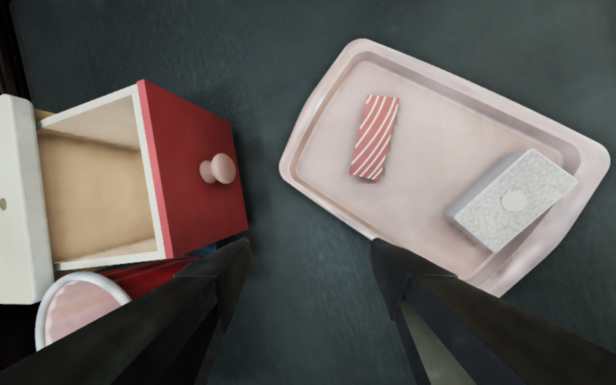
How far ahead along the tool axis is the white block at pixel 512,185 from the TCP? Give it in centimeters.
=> 6.0 centimeters
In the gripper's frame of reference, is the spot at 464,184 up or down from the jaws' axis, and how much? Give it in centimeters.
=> down: 1.4 centimeters
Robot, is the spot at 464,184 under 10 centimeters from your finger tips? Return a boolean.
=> false
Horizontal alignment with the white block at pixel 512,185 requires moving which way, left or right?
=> right
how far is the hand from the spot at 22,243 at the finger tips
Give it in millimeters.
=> 206 millimeters
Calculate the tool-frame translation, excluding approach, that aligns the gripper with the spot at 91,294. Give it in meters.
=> left: 0.175 meters, then down: 0.089 meters
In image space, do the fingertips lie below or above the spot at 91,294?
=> above
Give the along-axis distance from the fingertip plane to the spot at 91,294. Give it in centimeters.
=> 3.3 centimeters
